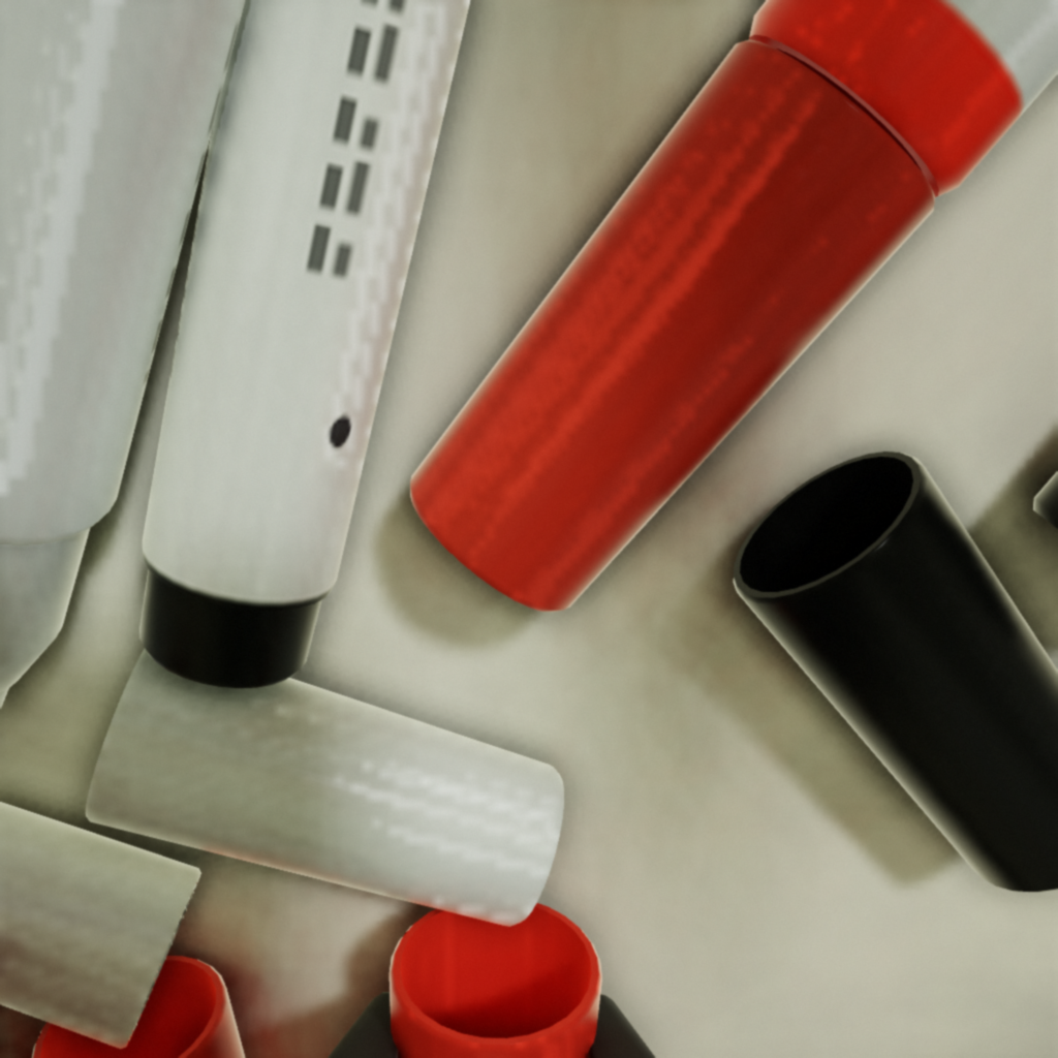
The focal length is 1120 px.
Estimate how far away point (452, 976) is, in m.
0.102
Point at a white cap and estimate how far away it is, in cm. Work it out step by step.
Pixel: (400, 773)
Edges: (108, 729), (557, 842)
Size in pixels = sqrt((557 - 108)^2 + (842 - 729)^2) = 463 px
Physical size ≈ 3.6 cm
Depth = focal length * physical size / size in pixels = 1120 * 3.6 / 463 = 8.7 cm
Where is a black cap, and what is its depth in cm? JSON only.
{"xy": [920, 604], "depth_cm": 8.0}
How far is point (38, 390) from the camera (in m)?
0.072
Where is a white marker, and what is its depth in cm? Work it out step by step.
Pixel: (269, 440)
Edges: (182, 306), (388, 354)
Size in pixels = sqrt((388 - 182)^2 + (354 - 306)^2) = 212 px
Physical size ≈ 1.4 cm
Depth = focal length * physical size / size in pixels = 1120 * 1.4 / 212 = 7.4 cm
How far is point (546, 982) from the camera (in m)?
0.101
